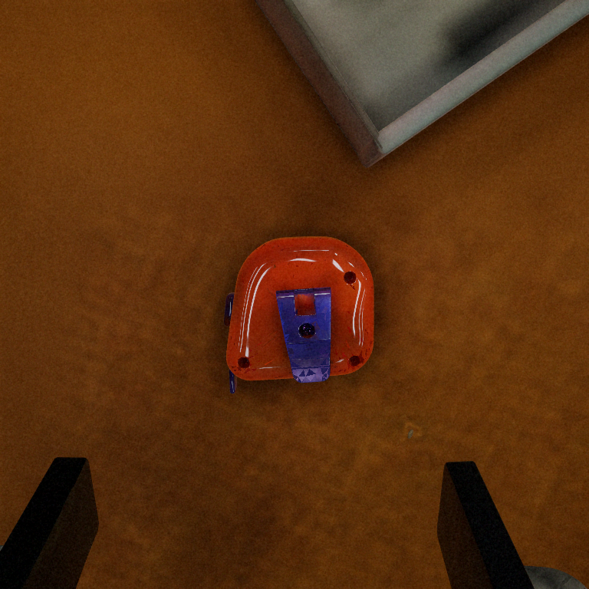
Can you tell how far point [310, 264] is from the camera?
20.0 centimeters.

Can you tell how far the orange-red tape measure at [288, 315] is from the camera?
19.8 centimeters.

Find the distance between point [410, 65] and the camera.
22.0 centimeters.

